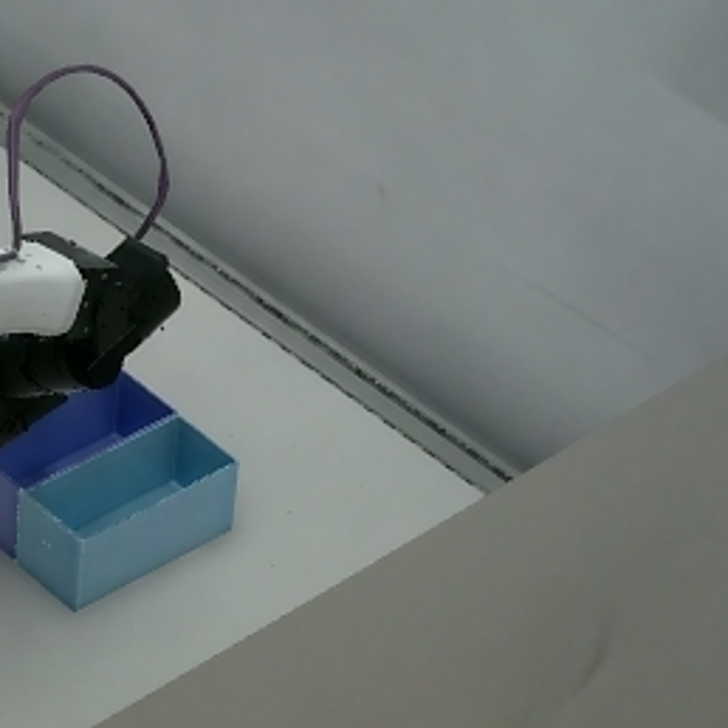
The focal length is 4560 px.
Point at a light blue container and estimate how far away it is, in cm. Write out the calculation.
Position in the image: (179, 503)
Opposite edges: (17, 566), (235, 457)
Size in the image = sqrt((235 - 17)^2 + (566 - 457)^2) = 244 px
Actual size ≈ 19.5 cm
Distance from the camera = focal length * actual size / size in the image = 4560 * 19.5 / 244 = 364.4 cm
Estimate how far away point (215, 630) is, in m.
3.577
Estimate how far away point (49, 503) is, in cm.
361.6
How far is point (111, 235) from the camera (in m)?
3.981
